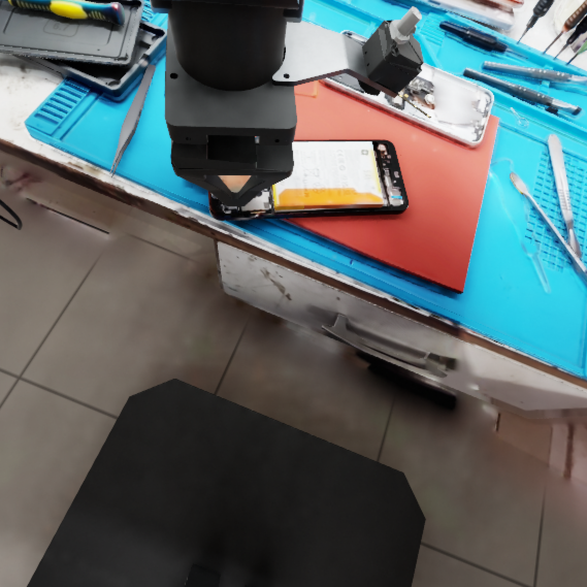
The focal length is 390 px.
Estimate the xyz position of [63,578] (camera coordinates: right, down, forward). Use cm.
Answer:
(-37.0, 45.8, 64.4)

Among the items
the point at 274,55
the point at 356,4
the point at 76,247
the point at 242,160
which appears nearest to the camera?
the point at 274,55

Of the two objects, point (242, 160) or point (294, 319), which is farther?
point (294, 319)

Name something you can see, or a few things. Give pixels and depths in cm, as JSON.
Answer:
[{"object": "drawer", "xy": [537, 399], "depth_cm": 39.1}, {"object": "white phone housing", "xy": [467, 112], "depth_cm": 37.4}]

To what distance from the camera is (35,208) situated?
1.11m

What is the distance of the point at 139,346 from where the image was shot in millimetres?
1024

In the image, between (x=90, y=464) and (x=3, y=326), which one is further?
(x=3, y=326)

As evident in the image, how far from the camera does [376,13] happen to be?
0.42 meters

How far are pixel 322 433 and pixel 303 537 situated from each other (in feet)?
1.05

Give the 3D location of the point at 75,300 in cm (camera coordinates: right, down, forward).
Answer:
(-57.5, 1.9, 104.3)

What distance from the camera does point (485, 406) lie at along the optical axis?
1086 mm

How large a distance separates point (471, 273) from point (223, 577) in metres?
0.66

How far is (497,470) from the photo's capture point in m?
1.03

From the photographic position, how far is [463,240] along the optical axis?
325 mm

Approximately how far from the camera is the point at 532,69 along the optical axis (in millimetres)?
404

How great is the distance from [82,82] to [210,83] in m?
0.21

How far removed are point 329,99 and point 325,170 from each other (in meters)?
0.09

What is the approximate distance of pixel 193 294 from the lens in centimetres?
108.9
